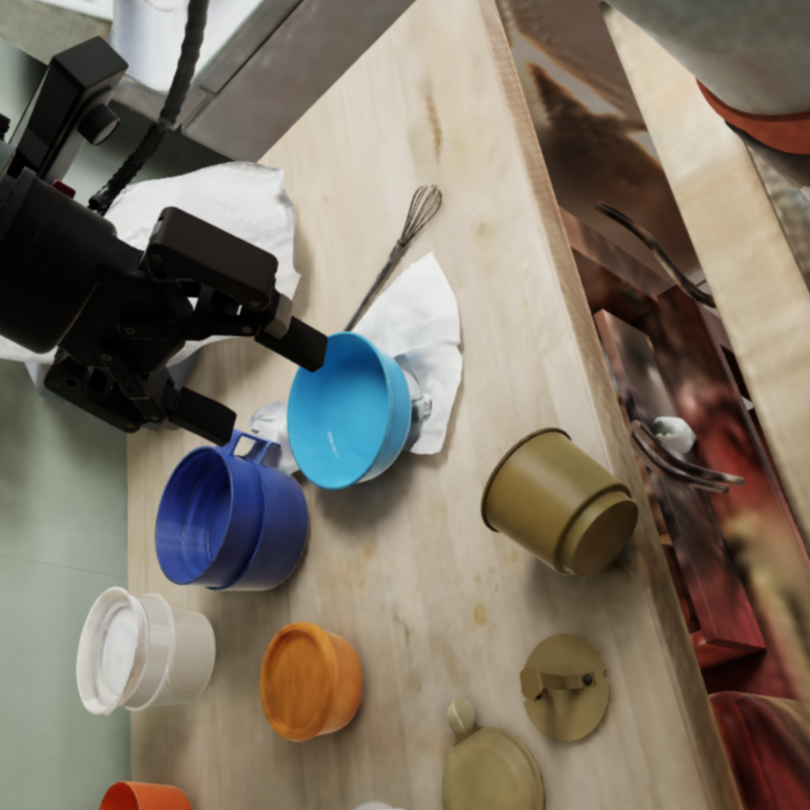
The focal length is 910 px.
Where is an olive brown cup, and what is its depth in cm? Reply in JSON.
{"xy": [543, 509], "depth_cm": 48.0}
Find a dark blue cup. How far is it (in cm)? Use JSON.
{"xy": [278, 491], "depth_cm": 70.4}
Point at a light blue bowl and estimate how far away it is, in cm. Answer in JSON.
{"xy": [351, 425], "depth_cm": 69.9}
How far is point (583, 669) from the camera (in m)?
0.505
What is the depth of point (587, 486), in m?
0.476
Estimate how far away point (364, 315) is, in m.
0.725
